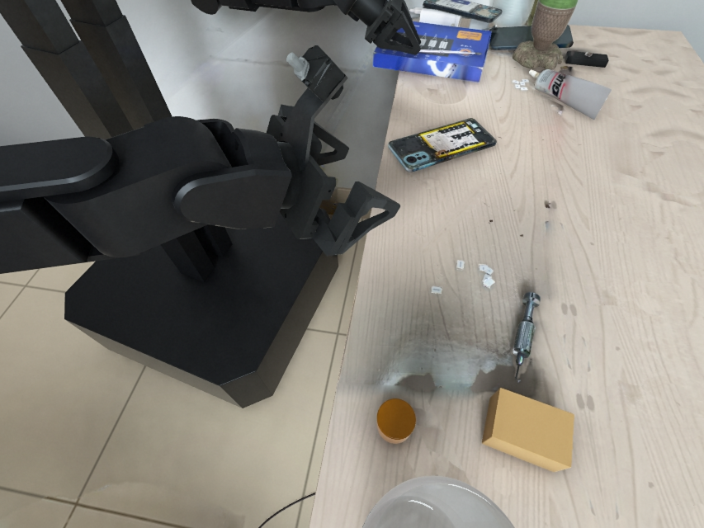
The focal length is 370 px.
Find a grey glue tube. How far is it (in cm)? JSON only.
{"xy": [584, 98], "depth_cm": 63.2}
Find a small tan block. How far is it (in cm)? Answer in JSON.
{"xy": [531, 423], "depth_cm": 33.1}
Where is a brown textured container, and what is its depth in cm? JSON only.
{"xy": [554, 11], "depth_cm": 66.3}
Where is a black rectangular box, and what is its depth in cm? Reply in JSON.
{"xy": [597, 62], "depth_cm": 73.4}
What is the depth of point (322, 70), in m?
0.26
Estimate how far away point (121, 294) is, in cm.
102.3
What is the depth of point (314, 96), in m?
0.29
